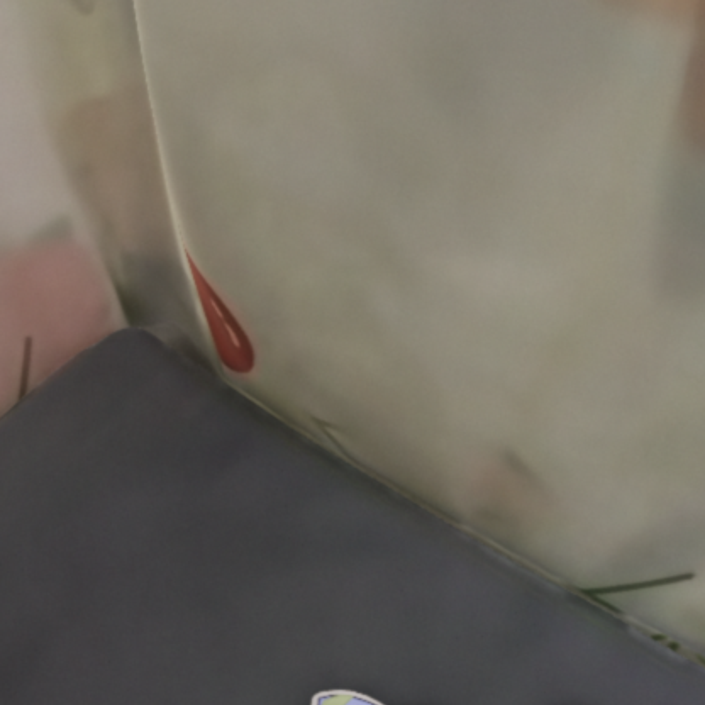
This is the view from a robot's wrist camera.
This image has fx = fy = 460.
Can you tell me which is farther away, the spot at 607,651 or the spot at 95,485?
The spot at 95,485
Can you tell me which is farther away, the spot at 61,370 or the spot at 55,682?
The spot at 61,370
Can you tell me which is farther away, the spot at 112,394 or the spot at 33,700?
The spot at 112,394
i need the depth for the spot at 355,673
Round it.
15 centimetres
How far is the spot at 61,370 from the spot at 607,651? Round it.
37 centimetres
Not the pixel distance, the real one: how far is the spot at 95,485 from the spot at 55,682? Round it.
11 centimetres
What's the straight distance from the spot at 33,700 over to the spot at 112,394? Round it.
19 centimetres
